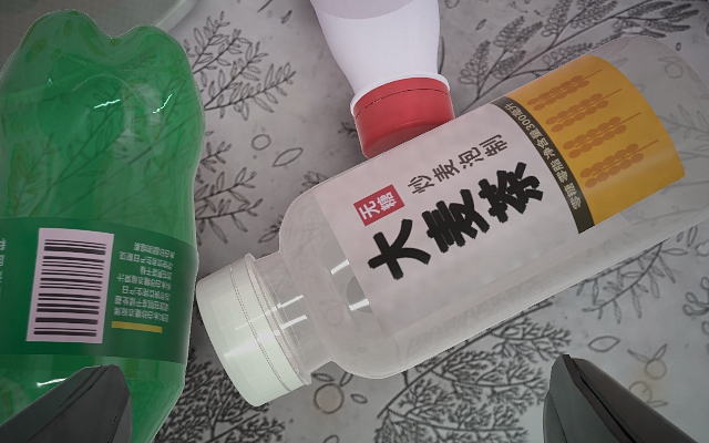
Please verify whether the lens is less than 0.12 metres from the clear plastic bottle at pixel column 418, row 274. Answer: No.
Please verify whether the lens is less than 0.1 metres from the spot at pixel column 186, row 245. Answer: No.
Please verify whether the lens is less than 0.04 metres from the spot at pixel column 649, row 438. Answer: No.
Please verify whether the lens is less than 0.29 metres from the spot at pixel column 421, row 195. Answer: Yes.
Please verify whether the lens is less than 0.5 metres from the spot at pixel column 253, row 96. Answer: Yes.
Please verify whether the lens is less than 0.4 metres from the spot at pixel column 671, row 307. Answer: Yes.
